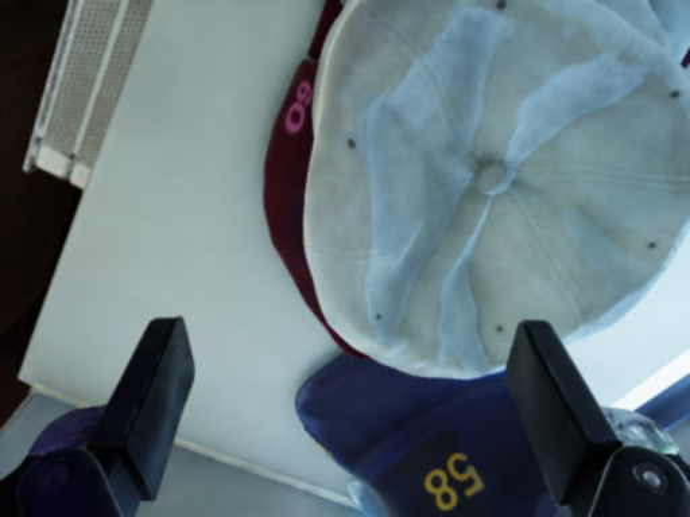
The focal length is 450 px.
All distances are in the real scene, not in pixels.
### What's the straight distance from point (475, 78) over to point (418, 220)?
57mm

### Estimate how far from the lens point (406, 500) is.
336mm

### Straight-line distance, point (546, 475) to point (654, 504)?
31mm

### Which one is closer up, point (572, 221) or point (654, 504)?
point (654, 504)

